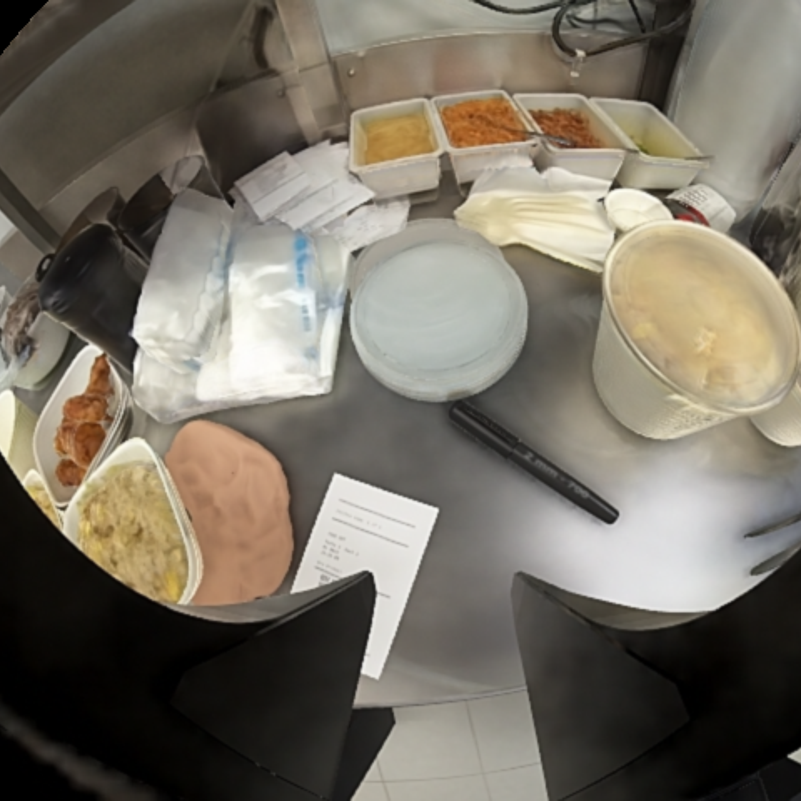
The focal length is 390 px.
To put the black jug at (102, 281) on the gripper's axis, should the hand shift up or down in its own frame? up
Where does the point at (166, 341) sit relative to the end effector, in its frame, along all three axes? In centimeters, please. left: 22.9 cm; up: 3.3 cm; forward: 17.4 cm
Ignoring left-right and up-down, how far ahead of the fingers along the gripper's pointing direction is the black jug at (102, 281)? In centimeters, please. about 17.0 cm
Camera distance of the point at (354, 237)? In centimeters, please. about 35.4 cm
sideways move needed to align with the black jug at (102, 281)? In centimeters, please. left: 29.2 cm
